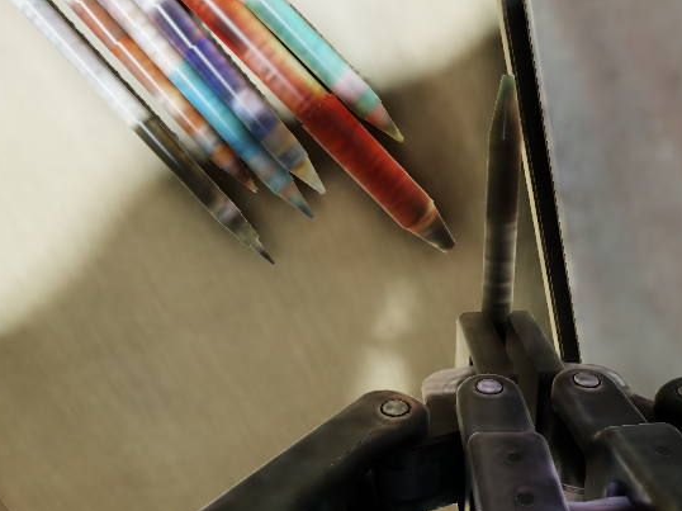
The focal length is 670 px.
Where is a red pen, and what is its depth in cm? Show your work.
Pixel: (327, 121)
Edges: (279, 100), (307, 72)
Apparent size = sqrt((307 - 279)^2 + (100 - 72)^2) = 40 px
Actual size: about 1.2 cm
Distance from the camera = focal length * actual size / apparent size = 670 * 1.2 / 40 = 20.1 cm
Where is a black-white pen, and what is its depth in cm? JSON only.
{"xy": [200, 185], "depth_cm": 21.1}
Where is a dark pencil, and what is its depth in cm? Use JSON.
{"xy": [500, 306], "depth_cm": 16.2}
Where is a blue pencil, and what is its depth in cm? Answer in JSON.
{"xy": [252, 154], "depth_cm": 20.7}
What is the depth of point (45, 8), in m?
0.193
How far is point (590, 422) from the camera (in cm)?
11.4
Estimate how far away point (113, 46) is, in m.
0.196
